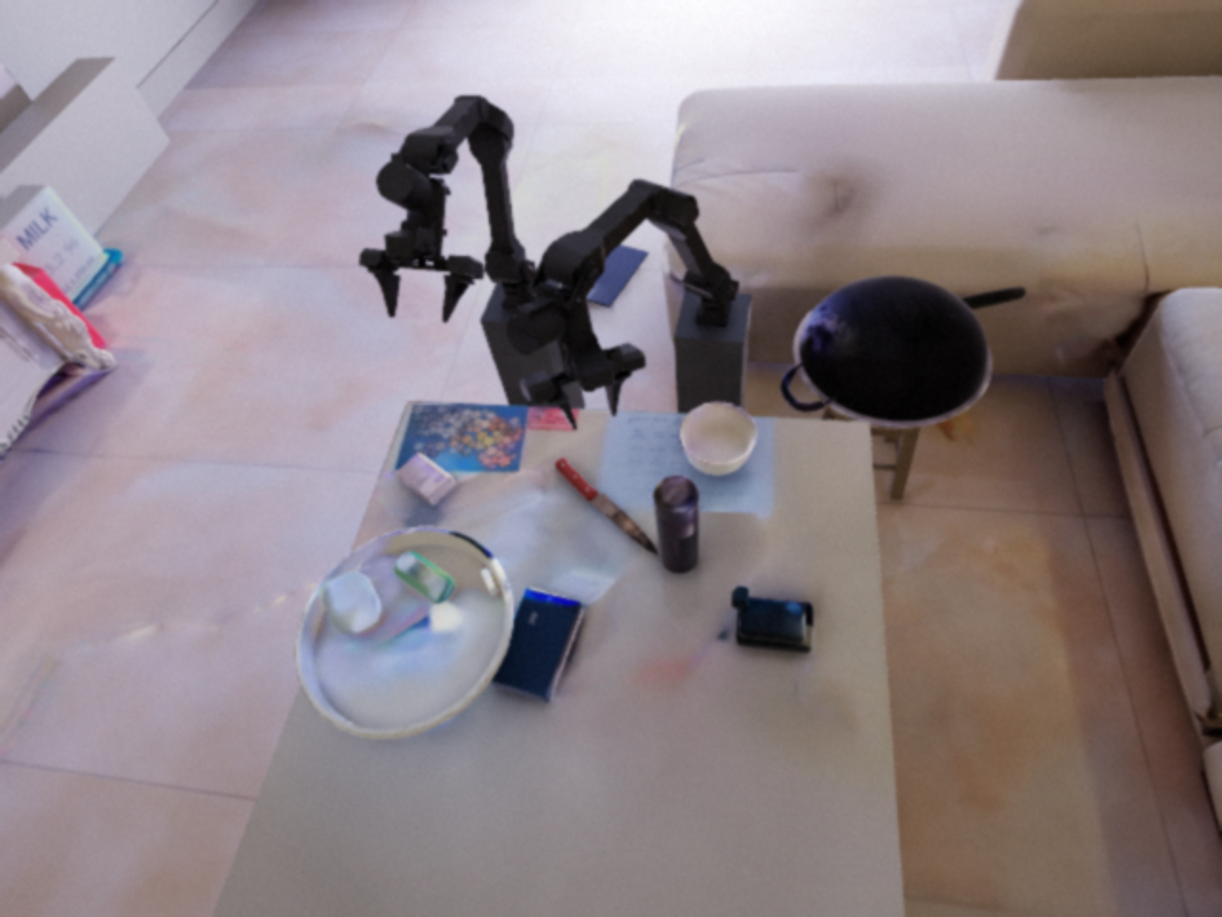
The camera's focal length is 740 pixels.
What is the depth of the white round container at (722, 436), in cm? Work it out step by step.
Actual size: about 12.8 cm
Edge pixels: (683, 449), (756, 425)
Size in pixels = sqrt((756 - 683)^2 + (449 - 425)^2) = 77 px
Distance from the camera = focal length * actual size / size in pixels = 740 * 12.8 / 77 = 123.0 cm
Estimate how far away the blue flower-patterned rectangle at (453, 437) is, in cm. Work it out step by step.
Actual size: about 22.5 cm
Edge pixels: (404, 437), (522, 439)
Size in pixels = sqrt((522 - 404)^2 + (439 - 437)^2) = 118 px
Distance from the camera = focal length * actual size / size in pixels = 740 * 22.5 / 118 = 141.1 cm
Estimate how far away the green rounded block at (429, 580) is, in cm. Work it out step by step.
Actual size: about 9.5 cm
Edge pixels: (399, 559), (450, 595)
Size in pixels = sqrt((450 - 399)^2 + (595 - 559)^2) = 62 px
Distance from the camera = focal length * actual size / size in pixels = 740 * 9.5 / 62 = 113.4 cm
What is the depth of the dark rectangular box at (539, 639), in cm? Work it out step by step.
Actual size: about 15.4 cm
Edge pixels: (520, 695), (555, 594)
Size in pixels = sqrt((555 - 520)^2 + (695 - 594)^2) = 107 px
Distance from the camera = focal length * actual size / size in pixels = 740 * 15.4 / 107 = 106.5 cm
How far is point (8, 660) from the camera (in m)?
1.73
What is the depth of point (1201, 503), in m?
1.33
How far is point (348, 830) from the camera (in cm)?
99.2
